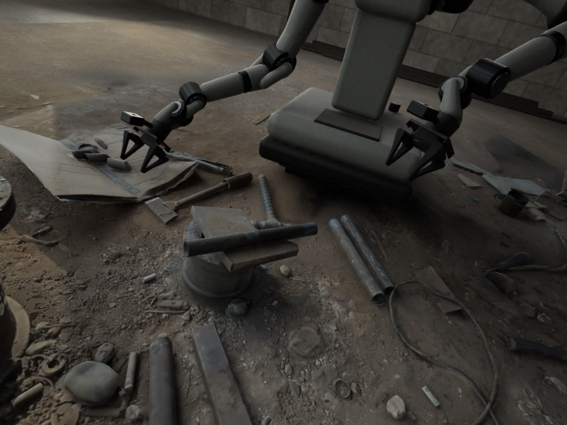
[request] Find out if point [62, 238] is farther than 30 centimetres from the camera
A: No B: Yes
[reply] B: Yes
[request] Say whether the smooth grey stone seen at [93, 373] is located less than 30 centimetres from the camera that shot this.
A: Yes B: No
[reply] B: No
[request] closer one? the grey pipe seen at [376, 268] / the light grey stone seen at [395, 407]
A: the grey pipe B: the light grey stone
[reply] B: the light grey stone
[request] camera to point [276, 363] distance pls
A: 224.6 centimetres B: 112.0 centimetres C: 55.8 centimetres
[reply] C: 55.8 centimetres
[request] Check: the steel bar seen at [214, 358] nearer than 20 centimetres to camera?
A: No B: Yes
[reply] A: No
[request] Is point [257, 398] more than 100 centimetres from where the picture was taken?
A: No B: Yes
[reply] A: No
